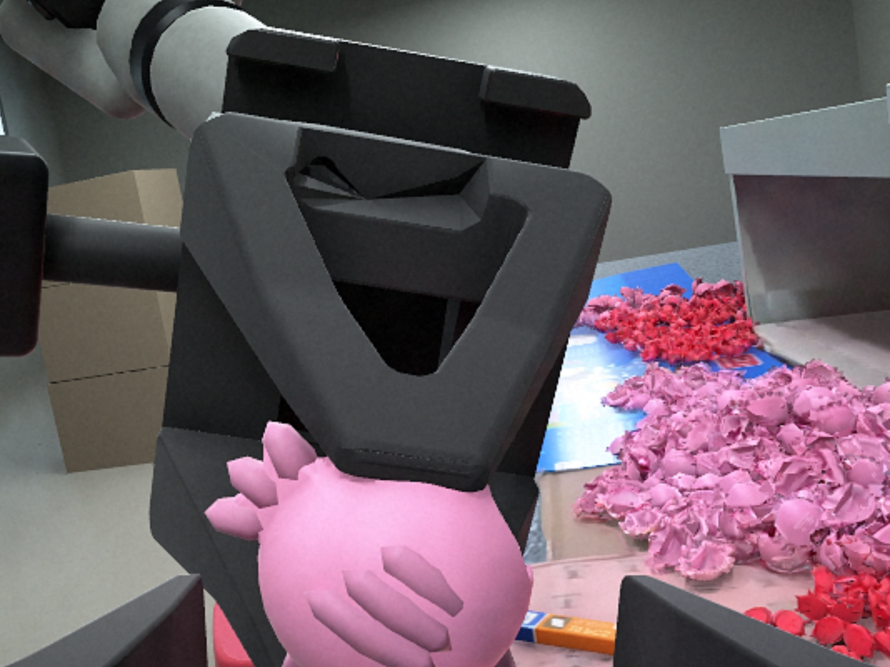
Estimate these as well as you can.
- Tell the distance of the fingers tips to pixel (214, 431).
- 3.1 inches.
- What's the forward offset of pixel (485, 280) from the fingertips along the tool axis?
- 2.2 inches.
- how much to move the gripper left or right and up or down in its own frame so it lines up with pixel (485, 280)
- 0.6 inches right and 0.9 inches up.
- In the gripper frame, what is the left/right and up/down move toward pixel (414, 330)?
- 0.2 inches right and 0.1 inches up.
